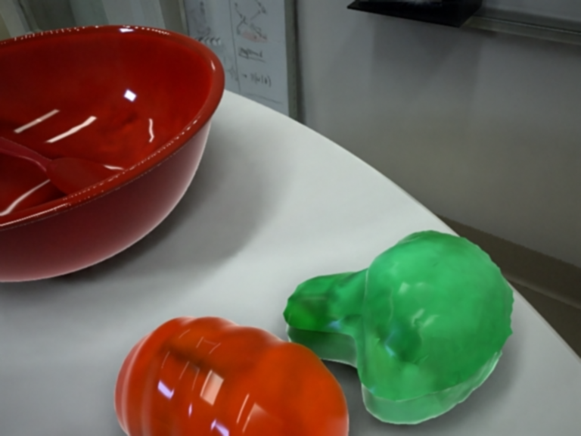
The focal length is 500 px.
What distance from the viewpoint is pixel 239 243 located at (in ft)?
0.699

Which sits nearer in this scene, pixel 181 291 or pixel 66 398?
pixel 66 398

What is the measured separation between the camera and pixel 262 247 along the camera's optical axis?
21.0 centimetres

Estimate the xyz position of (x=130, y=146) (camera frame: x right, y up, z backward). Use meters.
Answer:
(-0.083, 0.037, -0.262)

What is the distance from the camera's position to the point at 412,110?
104.0 cm

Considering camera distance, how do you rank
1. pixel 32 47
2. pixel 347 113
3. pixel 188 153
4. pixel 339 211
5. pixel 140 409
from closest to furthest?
pixel 140 409, pixel 188 153, pixel 339 211, pixel 32 47, pixel 347 113

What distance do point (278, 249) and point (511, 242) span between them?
3.248ft

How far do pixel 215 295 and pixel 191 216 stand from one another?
1.99 inches

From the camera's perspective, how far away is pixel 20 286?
0.204 metres

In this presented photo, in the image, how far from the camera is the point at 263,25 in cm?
112.3

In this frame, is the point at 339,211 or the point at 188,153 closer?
the point at 188,153

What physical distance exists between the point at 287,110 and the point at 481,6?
1.665ft

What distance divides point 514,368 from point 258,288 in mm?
92

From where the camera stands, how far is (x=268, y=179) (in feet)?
0.808

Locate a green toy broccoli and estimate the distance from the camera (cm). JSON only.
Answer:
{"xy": [408, 366], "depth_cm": 12.0}

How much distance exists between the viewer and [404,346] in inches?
4.73

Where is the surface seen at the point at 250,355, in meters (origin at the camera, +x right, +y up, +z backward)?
(-0.010, -0.032, -0.119)

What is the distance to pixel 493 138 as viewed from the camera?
965mm
